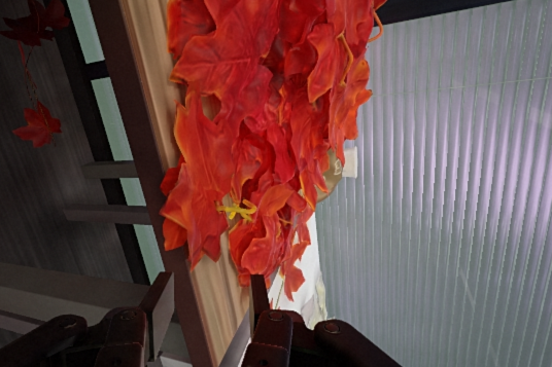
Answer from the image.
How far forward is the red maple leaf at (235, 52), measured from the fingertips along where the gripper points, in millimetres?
about 126 mm
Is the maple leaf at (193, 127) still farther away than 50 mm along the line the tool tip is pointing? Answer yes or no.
yes
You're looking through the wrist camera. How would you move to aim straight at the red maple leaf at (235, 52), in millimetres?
11 mm to the right, then 143 mm up
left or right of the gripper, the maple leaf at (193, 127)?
left
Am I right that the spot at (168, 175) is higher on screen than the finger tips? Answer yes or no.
yes
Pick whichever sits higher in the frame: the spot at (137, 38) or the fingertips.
the spot at (137, 38)
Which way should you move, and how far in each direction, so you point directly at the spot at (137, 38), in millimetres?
50 mm to the left, then 137 mm up
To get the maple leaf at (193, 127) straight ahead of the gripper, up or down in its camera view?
up
